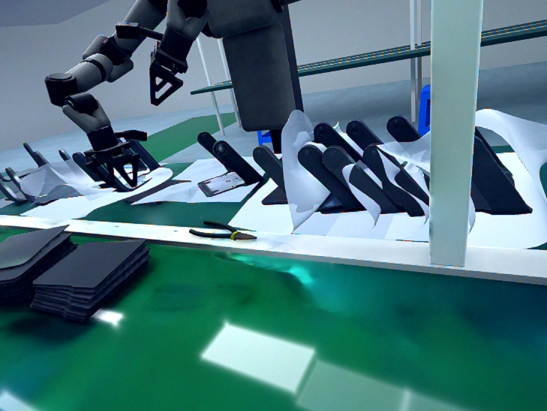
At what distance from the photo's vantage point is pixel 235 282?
0.492 meters

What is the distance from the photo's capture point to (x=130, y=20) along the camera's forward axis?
92.2cm

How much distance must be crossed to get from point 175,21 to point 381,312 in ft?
2.066

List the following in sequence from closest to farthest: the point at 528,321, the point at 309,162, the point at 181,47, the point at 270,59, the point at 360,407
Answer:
the point at 360,407 < the point at 528,321 < the point at 309,162 < the point at 181,47 < the point at 270,59

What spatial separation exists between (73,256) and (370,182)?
53.6cm

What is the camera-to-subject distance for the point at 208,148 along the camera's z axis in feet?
2.930

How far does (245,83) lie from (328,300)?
75.7 cm

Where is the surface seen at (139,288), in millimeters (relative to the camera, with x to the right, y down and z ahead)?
(-215, 133, 528)

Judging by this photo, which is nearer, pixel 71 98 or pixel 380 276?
pixel 380 276

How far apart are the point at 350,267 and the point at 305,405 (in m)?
0.211

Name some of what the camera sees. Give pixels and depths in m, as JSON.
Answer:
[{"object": "thin sheet", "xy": [182, 192], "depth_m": 0.820}, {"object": "dark grey plate", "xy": [83, 265], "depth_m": 0.562}, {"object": "dark u-shaped bracket", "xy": [220, 149], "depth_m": 0.739}]

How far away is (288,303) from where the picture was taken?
0.430 meters

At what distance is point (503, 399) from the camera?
27.8 cm

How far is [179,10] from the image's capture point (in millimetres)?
647

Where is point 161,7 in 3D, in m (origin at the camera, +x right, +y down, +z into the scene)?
(-0.303, -0.536, 0.900)

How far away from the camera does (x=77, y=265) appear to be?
0.566 m

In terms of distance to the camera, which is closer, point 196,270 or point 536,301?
point 536,301

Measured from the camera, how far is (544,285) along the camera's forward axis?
14.90 inches
